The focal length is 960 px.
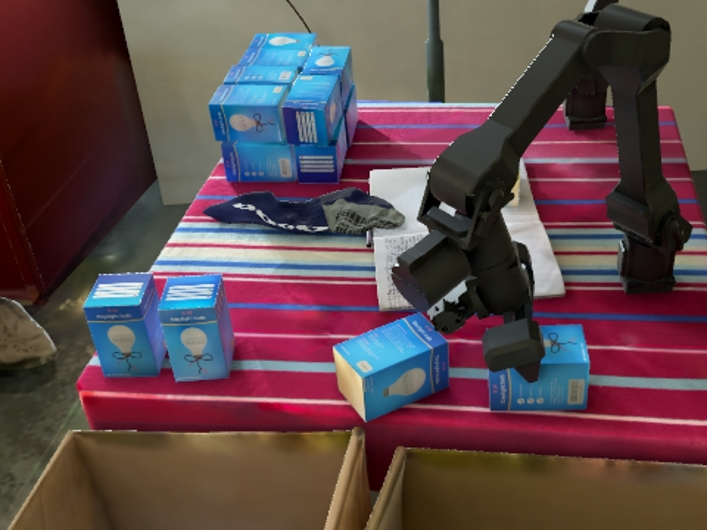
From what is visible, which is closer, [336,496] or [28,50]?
[336,496]

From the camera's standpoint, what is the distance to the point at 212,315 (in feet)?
3.690

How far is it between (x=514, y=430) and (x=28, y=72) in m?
1.862

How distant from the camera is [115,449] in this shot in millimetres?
1209

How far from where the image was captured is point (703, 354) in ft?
3.767

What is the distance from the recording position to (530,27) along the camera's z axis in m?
2.688

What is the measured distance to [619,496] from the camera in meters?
1.087

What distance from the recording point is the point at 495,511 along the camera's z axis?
1.144m

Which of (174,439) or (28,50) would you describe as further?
(28,50)

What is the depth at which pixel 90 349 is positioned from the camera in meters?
2.478

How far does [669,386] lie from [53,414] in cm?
161.6

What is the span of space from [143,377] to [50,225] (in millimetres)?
1575

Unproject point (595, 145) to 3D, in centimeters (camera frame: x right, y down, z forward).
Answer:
(40.4, -20.0, 158.0)

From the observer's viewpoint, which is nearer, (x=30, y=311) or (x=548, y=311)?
(x=548, y=311)

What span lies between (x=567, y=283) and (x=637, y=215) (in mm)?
166

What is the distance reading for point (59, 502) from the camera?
1179 mm

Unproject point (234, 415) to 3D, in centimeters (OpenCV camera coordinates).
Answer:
(-14.3, 18.2, 115.8)
